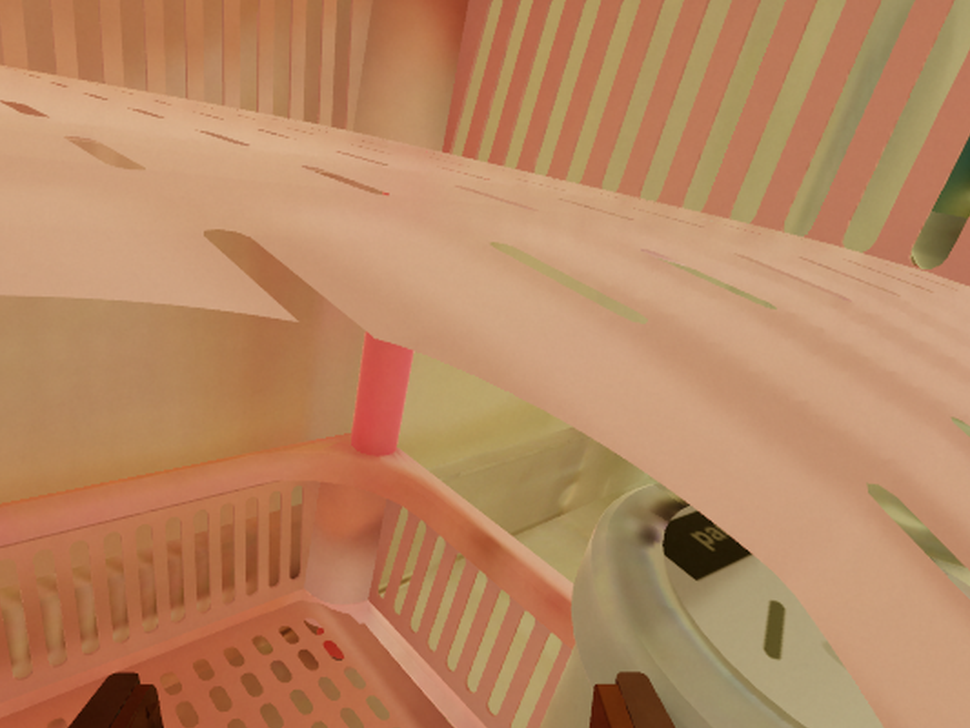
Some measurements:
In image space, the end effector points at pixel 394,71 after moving up.
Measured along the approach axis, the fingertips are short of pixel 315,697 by 154 mm.
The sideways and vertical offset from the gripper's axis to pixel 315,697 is 49 mm left and 155 mm down.
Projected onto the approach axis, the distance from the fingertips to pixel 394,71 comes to 212 mm.
